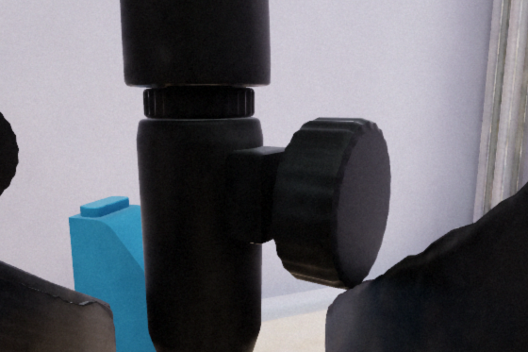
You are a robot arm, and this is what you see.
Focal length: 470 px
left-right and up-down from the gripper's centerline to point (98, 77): left 92 millimeters; up 6 millimeters
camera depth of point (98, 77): 323 millimeters
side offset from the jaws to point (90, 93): left 98 millimeters
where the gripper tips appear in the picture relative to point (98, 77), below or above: below
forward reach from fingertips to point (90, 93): 247 millimeters
